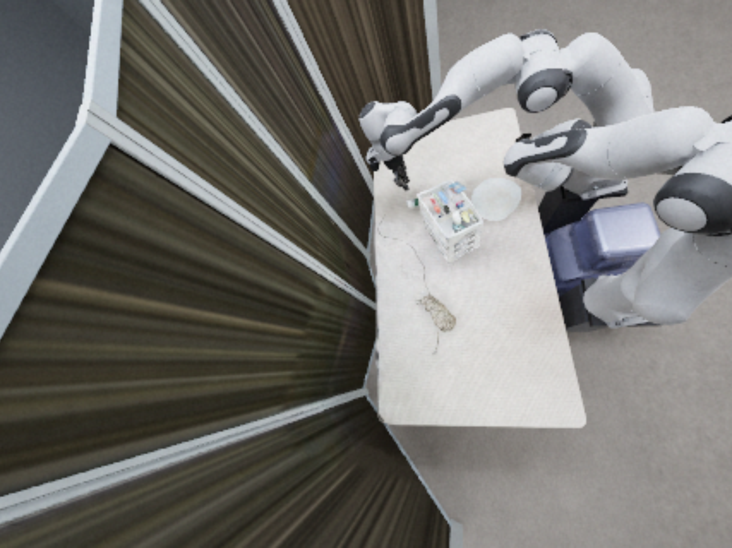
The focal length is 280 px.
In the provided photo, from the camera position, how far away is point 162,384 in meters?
0.57

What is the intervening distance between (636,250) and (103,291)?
145.9 centimetres

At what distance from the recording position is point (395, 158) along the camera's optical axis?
102.2cm

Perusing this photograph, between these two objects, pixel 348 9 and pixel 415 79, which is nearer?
pixel 348 9

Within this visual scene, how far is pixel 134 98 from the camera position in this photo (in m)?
0.50

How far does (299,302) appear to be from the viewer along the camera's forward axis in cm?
95.5

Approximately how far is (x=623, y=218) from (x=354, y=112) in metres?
1.33

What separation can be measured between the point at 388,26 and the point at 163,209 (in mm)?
1406

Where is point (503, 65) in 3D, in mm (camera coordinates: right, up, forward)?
(339, 511, 678)

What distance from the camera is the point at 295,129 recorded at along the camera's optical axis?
1162 mm

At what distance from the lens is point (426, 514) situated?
1320mm

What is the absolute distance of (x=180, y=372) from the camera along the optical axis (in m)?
0.60

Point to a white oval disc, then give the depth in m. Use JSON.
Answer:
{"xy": [487, 204], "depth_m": 1.196}

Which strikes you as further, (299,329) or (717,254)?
(299,329)

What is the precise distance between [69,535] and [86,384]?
203mm

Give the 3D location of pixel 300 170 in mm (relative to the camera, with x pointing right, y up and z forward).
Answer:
(-267, 432, 1205)

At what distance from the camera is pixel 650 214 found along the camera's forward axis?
0.97 m

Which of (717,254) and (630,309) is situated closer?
(717,254)
